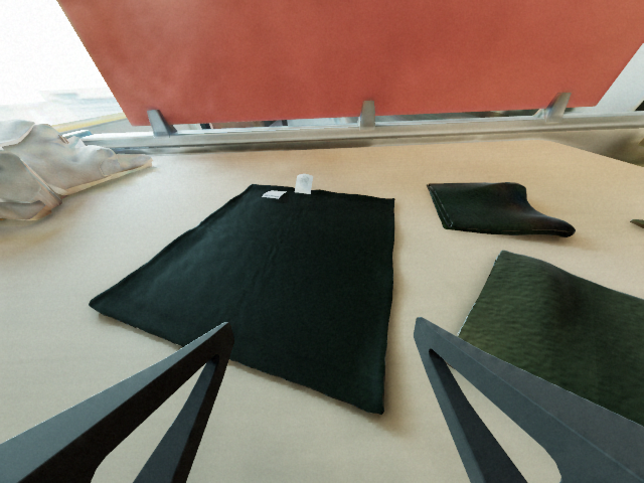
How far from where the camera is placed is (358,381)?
14.7 cm

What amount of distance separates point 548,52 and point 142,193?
111.9 centimetres

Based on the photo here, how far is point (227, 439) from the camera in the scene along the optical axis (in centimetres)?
12.9

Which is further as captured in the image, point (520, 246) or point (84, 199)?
point (84, 199)

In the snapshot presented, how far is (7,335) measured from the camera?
18.9 centimetres

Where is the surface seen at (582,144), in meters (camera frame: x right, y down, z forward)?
(0.896, -0.335, 0.651)

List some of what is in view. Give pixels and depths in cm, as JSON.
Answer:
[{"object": "crumpled pale towel", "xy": [40, 149], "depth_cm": 38.3}, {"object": "folded black towel", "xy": [508, 207], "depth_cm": 30.6}]

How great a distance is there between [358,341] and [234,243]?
0.211 m

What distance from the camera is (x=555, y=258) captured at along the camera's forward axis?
9.41 inches

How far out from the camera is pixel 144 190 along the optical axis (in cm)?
43.0

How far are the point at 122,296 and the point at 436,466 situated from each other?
0.319 meters

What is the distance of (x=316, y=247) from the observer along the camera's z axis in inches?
10.37

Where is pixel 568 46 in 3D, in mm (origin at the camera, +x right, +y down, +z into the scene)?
(677, -536, 520)

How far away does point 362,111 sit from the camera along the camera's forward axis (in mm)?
593

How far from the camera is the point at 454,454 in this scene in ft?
0.396

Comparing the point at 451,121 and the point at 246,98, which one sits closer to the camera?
the point at 246,98

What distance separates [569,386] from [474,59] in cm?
77.7

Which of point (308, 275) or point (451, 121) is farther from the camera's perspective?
point (451, 121)
